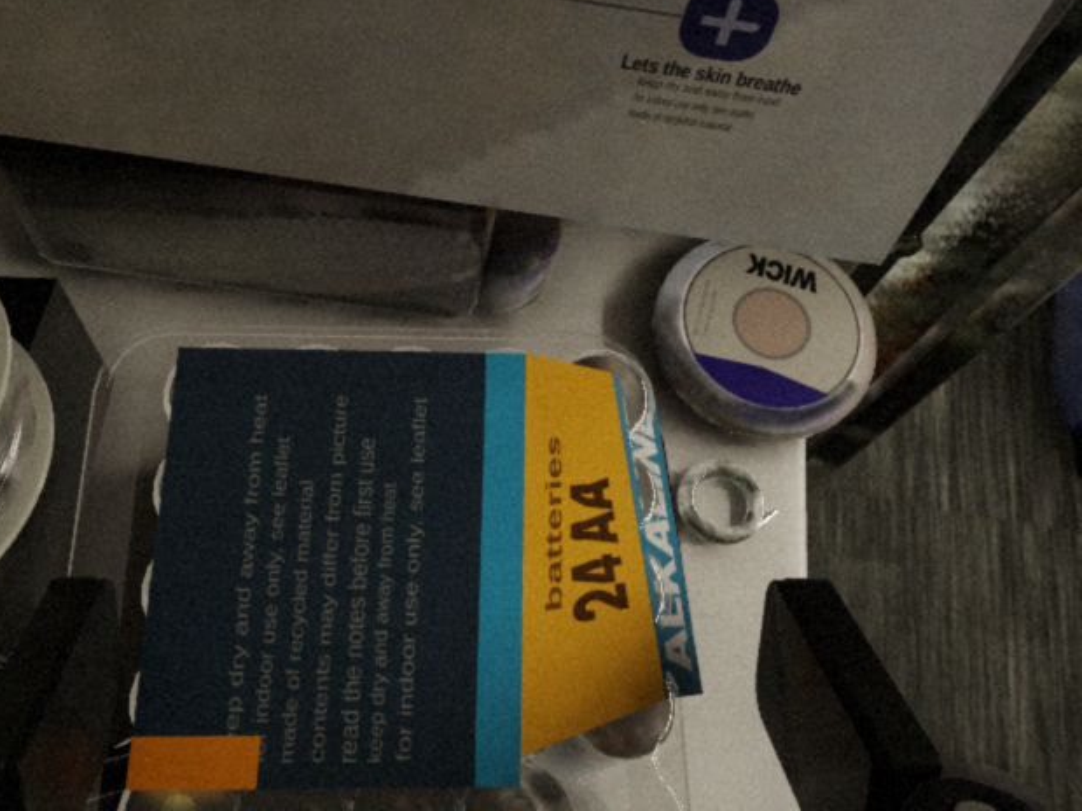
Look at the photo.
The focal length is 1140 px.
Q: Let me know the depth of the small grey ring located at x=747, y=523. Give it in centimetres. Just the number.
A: 21.1
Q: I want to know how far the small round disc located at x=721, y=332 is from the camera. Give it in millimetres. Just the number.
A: 219
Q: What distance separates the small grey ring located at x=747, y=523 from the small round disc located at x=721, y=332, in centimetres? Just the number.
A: 3.6
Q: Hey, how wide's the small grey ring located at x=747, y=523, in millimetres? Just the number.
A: 16
